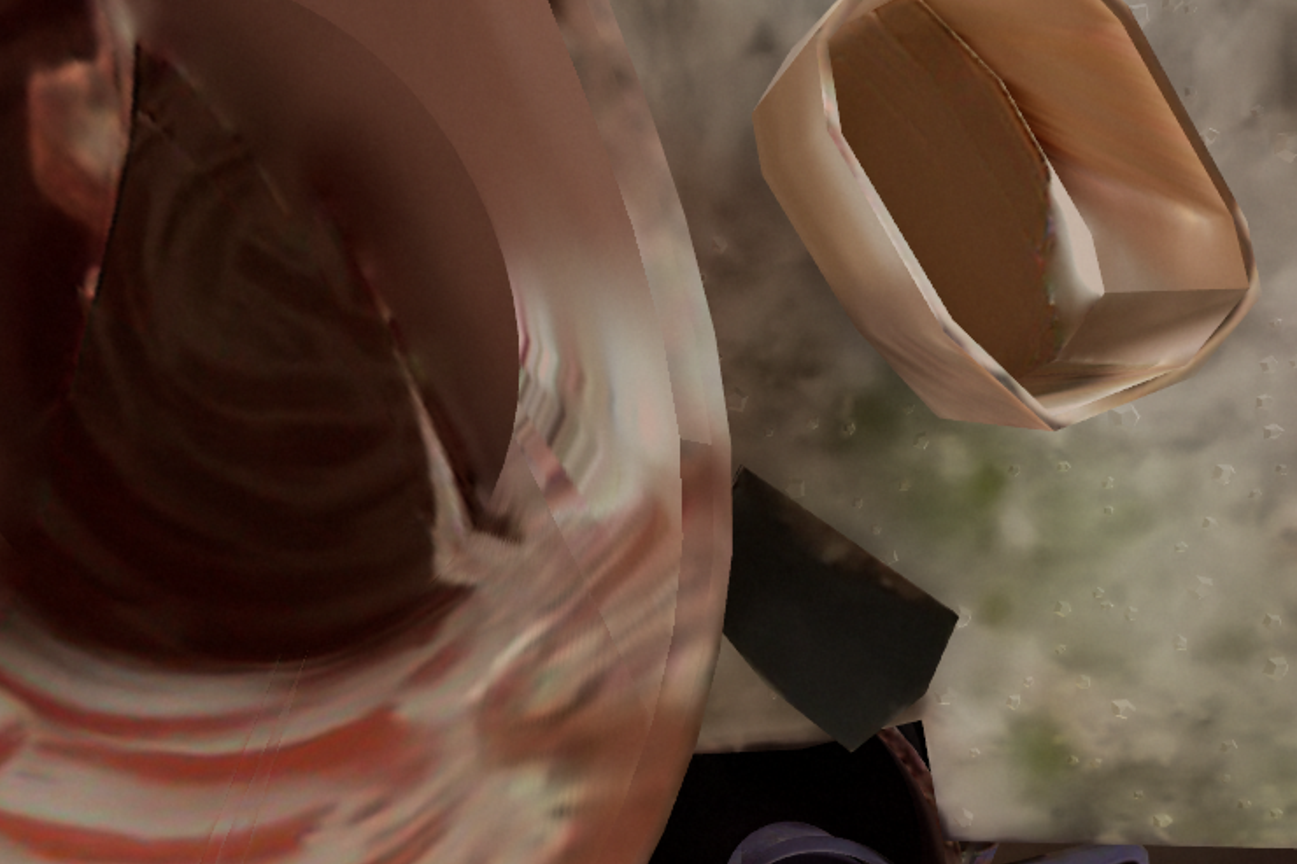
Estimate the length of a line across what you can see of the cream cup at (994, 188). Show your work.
Physical size ≈ 9.1 cm
Edges: (827, 281), (1173, 90)
Apparent size = √((1173 − 827)² + (281 − 90)²) = 395 px
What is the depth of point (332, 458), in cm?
28.1
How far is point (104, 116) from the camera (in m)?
0.27
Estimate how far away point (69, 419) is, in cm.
28.7
